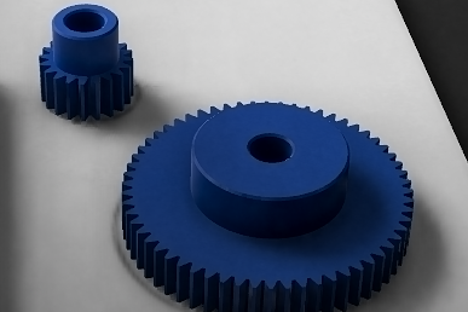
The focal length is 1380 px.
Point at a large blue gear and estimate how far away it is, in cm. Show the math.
Pixel: (324, 220)
Edges: (122, 213), (412, 213)
Size in the image = 412 − 122 = 290 px
Physical size ≈ 6.0 cm
Depth = focal length × physical size ÷ size in the image = 1380 × 6.0 ÷ 290 = 28.6 cm
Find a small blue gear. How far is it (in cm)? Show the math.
Pixel: (102, 84)
Edges: (82, 3), (88, 115)
Size in the image = √((88 − 82)² + (115 − 3)²) = 112 px
Physical size ≈ 2.6 cm
Depth = focal length × physical size ÷ size in the image = 1380 × 2.6 ÷ 112 = 32.0 cm
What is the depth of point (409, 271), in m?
0.290
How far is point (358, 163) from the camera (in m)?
0.302
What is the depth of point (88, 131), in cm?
32.2
